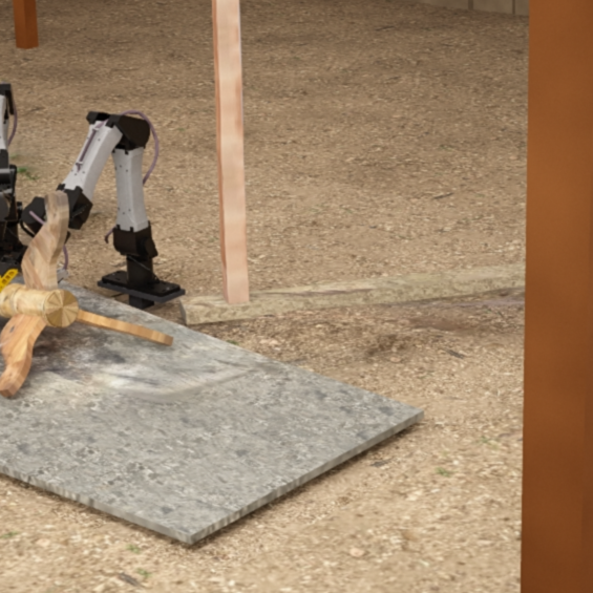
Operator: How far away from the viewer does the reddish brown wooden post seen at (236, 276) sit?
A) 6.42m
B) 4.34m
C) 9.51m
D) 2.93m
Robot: B
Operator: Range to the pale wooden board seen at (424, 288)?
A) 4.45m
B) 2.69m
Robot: A
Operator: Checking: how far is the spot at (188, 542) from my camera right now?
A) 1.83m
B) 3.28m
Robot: B
